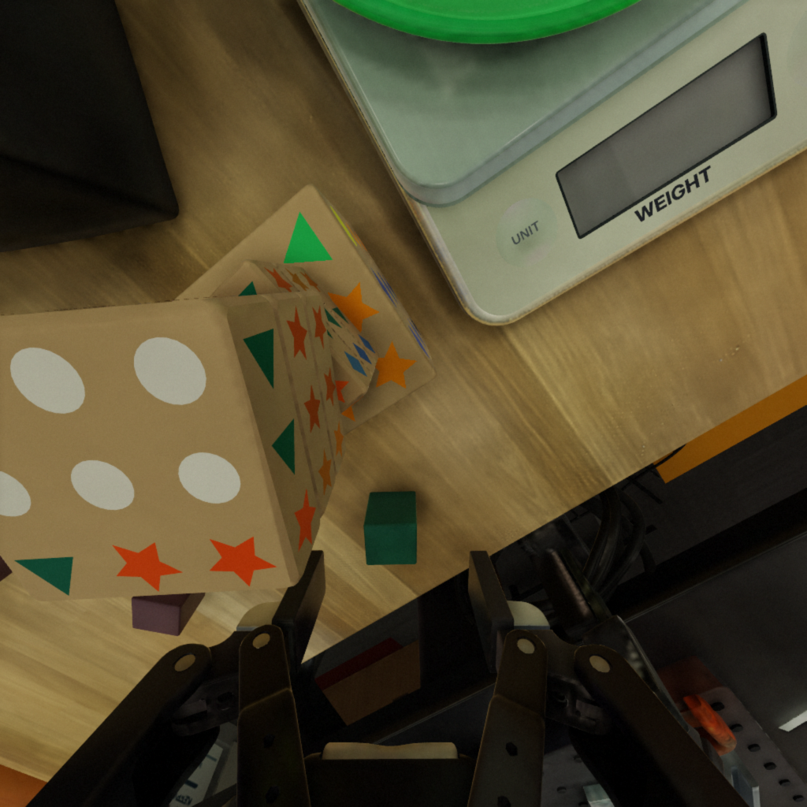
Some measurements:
Which way should you move, and how far in each direction, so you point directly at the spot at (708, 381) (centimeters)? -> right: 14.7 and up: 8.4
how far is the hand from the spot at (471, 648) at the finger tips
Give it in centimeters. -> 16.3
Where do I need to move, side to side and up and down, to be pointing at the spot at (175, 270) (centimeters)? -> left: 9.2 and up: 13.1
Tell me how much farther the gripper must advance to line up with the spot at (175, 270). Give it in centimeters. -> 0.6
